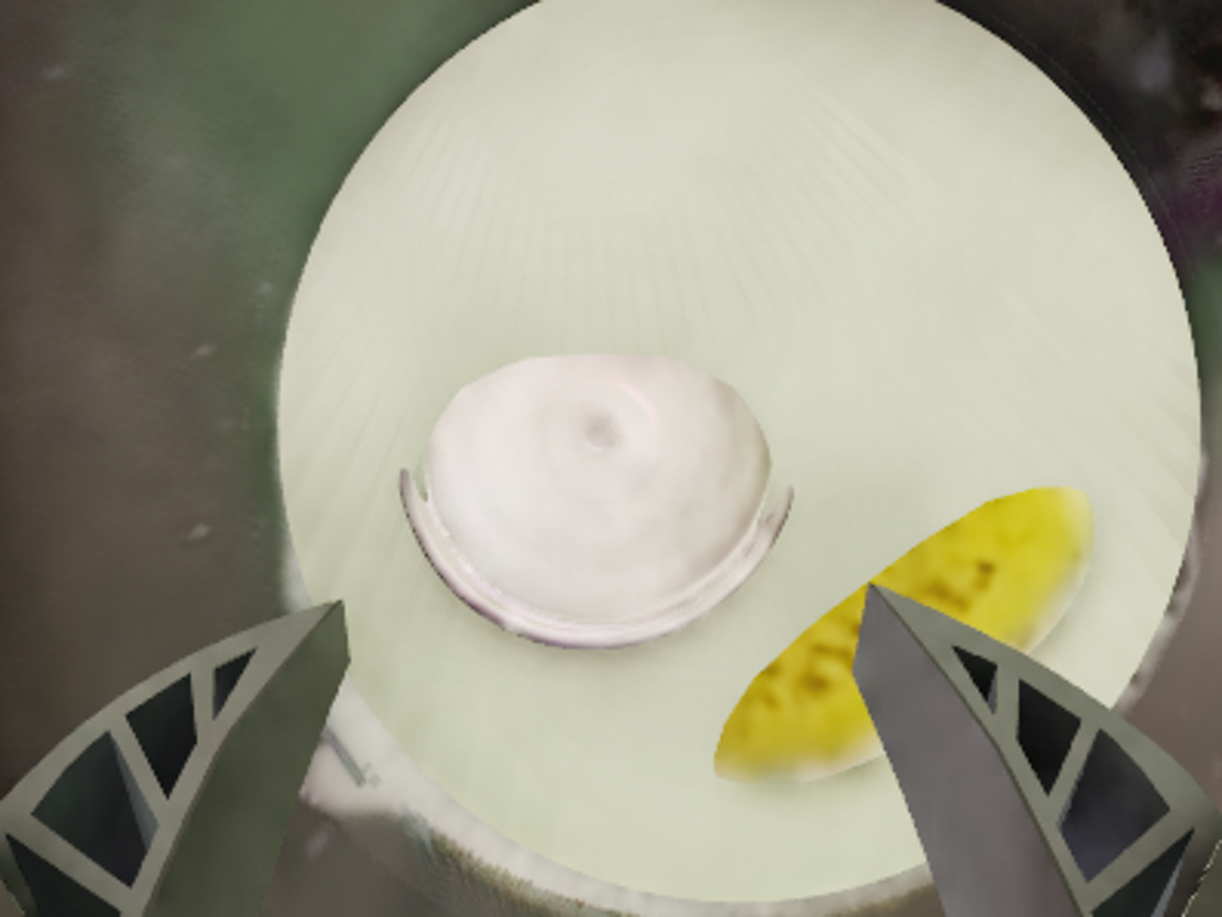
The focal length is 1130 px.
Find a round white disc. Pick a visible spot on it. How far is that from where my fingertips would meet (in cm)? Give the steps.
Where the fingertips would meet: pixel (602, 632), depth ~ 15.2 cm
Round white disc: pixel (521, 460), depth ~ 27.7 cm
Ahead = object depth - fingertip depth = 27.7 - 15.2 = 12.5 cm
Right of the fingertips ~ -1.5 cm
Down from the fingertips ~ -2.7 cm
Distance = sqrt(ahead**2 + right**2 + down**2) = sqrt(12.5**2 + (-1.5)**2 + (-2.7)**2) = 12.9 cm
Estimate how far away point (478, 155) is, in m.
0.279
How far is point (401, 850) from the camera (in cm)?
27.8
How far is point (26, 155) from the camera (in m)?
0.223
